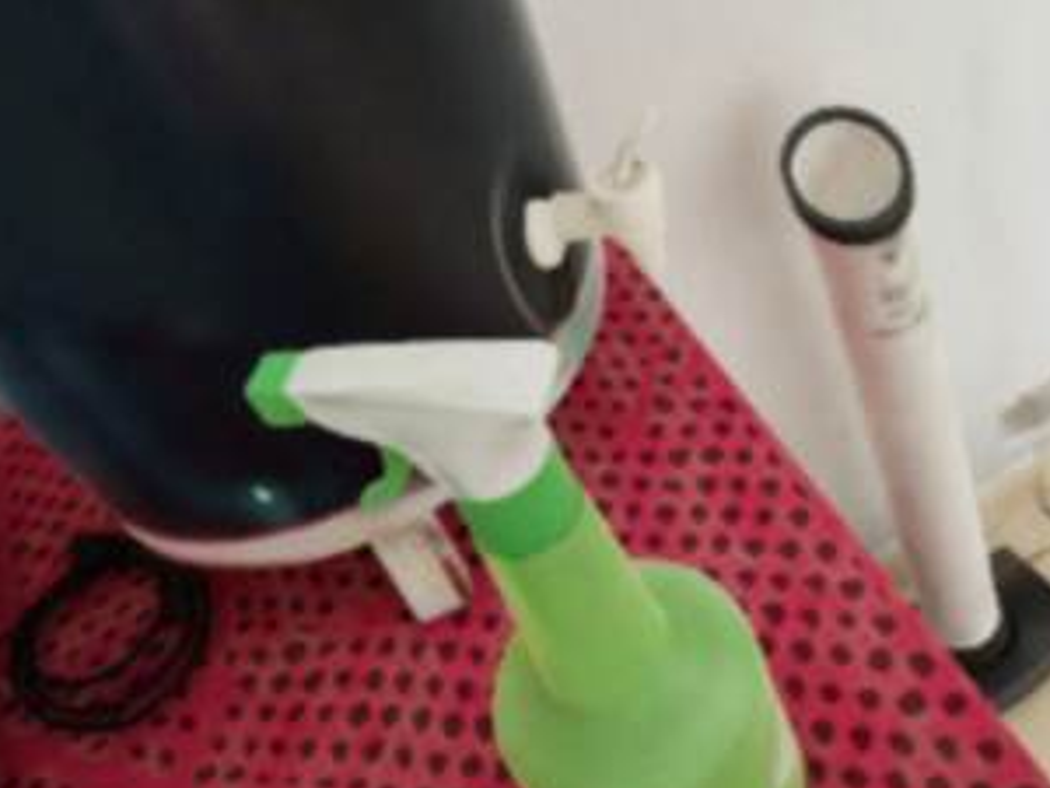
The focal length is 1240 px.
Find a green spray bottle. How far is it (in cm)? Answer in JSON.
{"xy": [631, 660], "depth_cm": 33.6}
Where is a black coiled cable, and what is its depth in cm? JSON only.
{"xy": [99, 548], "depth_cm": 57.9}
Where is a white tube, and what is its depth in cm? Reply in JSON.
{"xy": [887, 323], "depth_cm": 87.0}
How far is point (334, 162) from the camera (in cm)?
37.5
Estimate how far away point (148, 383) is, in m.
0.406
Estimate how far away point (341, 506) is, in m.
0.455
